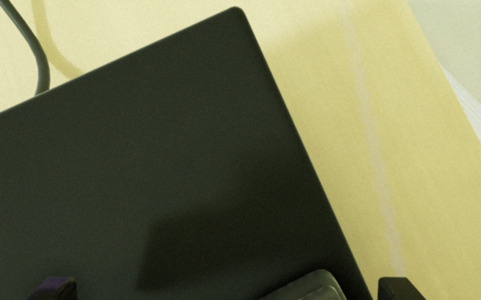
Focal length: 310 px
how far do the fingers have to go forward to get to the spot at (x=74, y=248)
0.9 cm.
Does the spot at (x=107, y=265) lie left or right of the jaws?
a. left b. right
a.
Compute the lateral displacement of the spot at (x=74, y=248) from the center of the fingertips.
a. left: 5.4 cm b. right: 5.4 cm
a.
Before grasping the spot at (x=166, y=197), should you move the gripper right?
a. No b. Yes
a.
